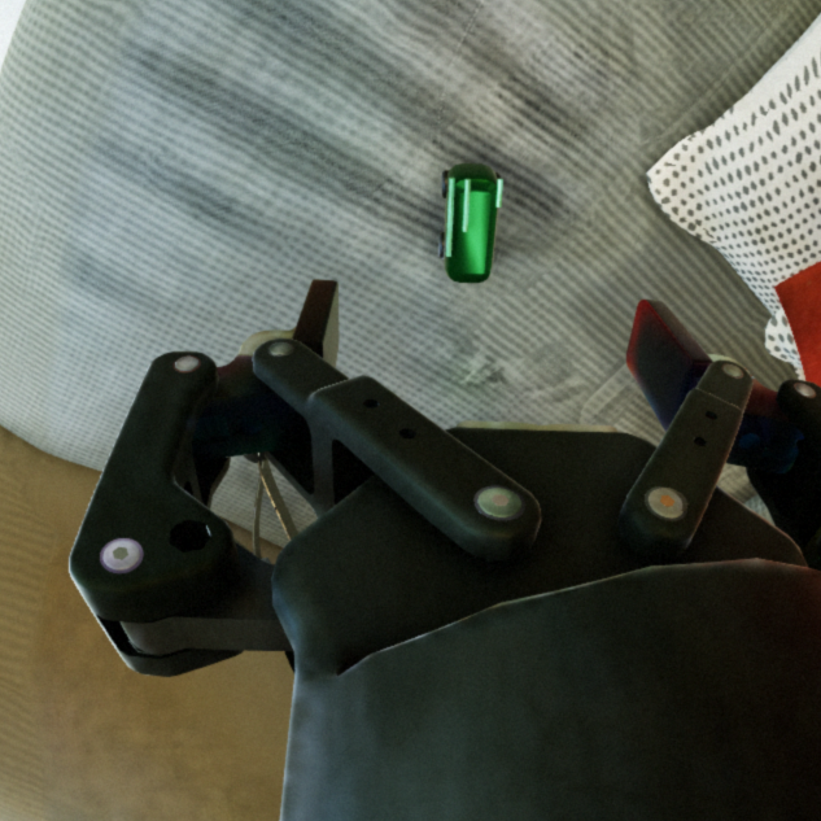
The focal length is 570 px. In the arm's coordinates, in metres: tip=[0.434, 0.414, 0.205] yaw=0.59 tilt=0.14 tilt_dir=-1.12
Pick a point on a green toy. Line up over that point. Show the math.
Green toy: pixel (471, 191)
Going straight down, the gripper lands at: (460, 153)
Offset right in the picture: about 0.004 m
Offset up in the picture: about -0.006 m
Picture right, in the arm's axes = (cos(yaw), sin(yaw)) = (cos(0.59), sin(0.59)) = (0.831, 0.556)
Picture up, in the arm's axes = (-sin(yaw), cos(yaw)) = (-0.556, 0.831)
Move = offset right * picture right + offset up * picture up = 0.004 * (0.831, 0.556) + (-0.006) * (-0.556, 0.831) = (0.007, -0.003) m
Target = tip + move = (0.434, 0.414) + (0.007, -0.003) = (0.441, 0.411) m
Length of the move = sqrt(0.007^2 + (-0.003)^2) = 0.008 m
Lined up already (within 0.02 m)? 0.008 < 0.02, so yes
